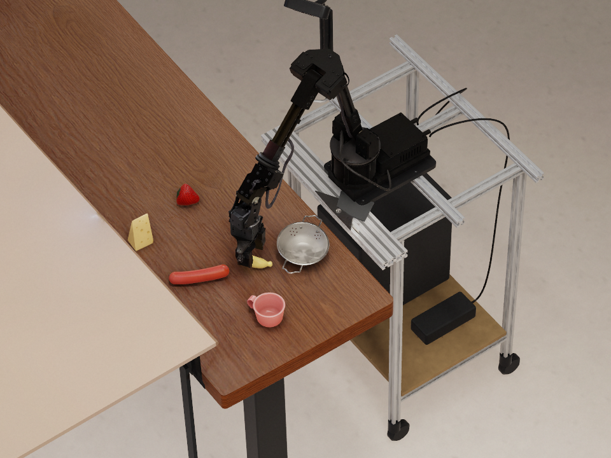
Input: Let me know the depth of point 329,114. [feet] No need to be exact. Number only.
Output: 15
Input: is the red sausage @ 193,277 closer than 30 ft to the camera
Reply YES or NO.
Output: YES
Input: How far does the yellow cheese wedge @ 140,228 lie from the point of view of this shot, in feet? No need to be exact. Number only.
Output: 14
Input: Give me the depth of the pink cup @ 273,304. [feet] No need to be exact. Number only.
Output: 14
